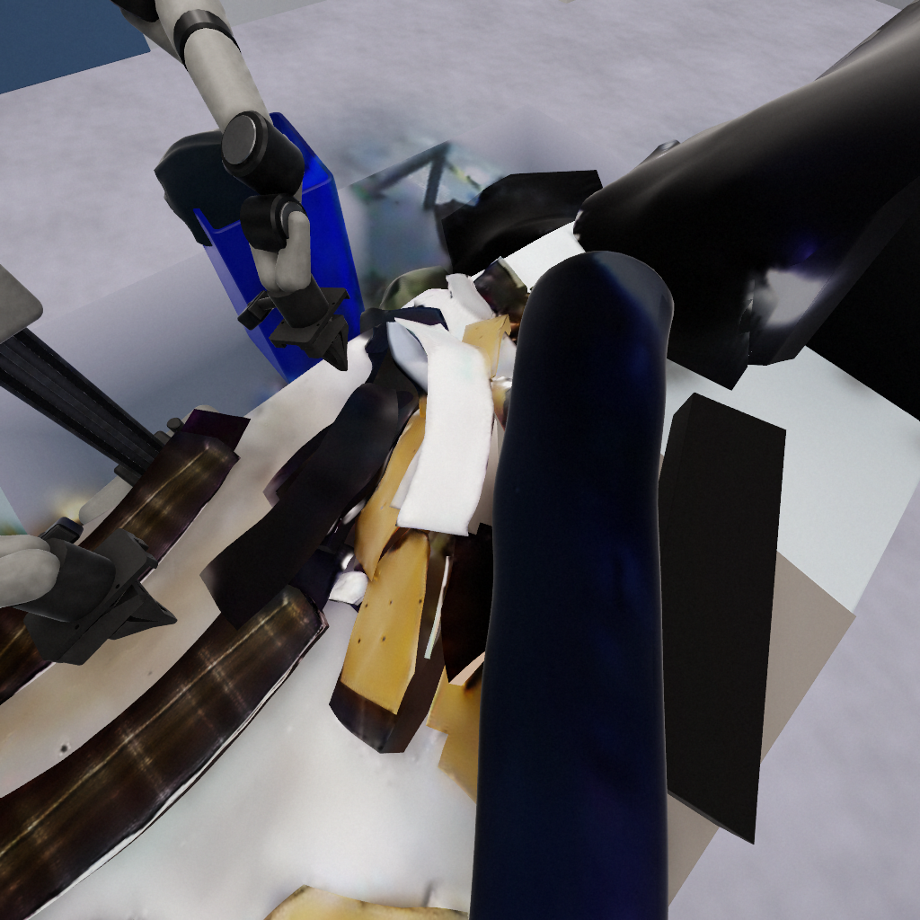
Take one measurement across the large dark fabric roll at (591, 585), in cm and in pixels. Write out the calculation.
Actual size ≈ 15.1 cm
Edges: (493, 584), (661, 586)
Apparent size = √((661 - 493)² + (586 - 584)²) = 168 px
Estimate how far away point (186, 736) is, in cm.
47.7
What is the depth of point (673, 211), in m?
0.737
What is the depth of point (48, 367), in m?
0.816
